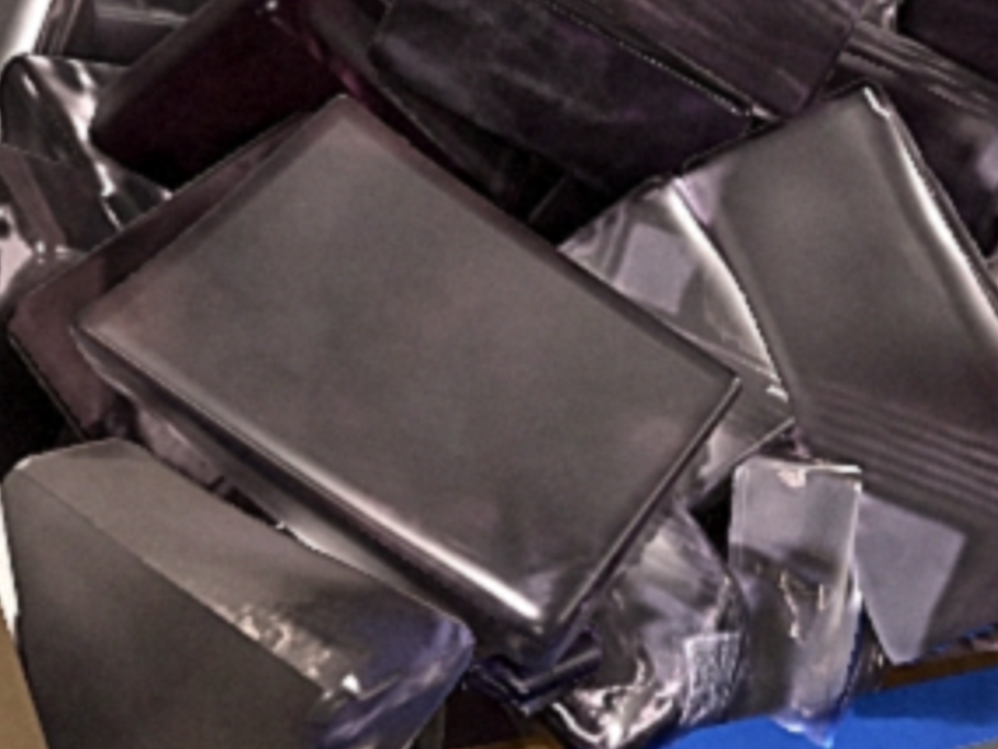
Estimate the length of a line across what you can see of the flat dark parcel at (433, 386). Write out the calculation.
Real span ≈ 29.2 cm
Endpoints: (218, 203), (627, 552)
Span in the image = √((627 - 218)² + (552 - 203)²) = 538 px
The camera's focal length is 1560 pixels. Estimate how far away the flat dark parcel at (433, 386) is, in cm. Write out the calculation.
Depth = focal length · real span / span in the image = 1560 · 29.2 / 538 = 84.7 cm
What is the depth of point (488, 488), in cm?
78.9
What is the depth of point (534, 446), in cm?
81.1
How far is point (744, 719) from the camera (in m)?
0.901
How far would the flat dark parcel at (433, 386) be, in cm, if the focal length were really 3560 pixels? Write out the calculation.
Depth = focal length · real span / span in the image = 3560 · 29.2 / 538 = 193.2 cm
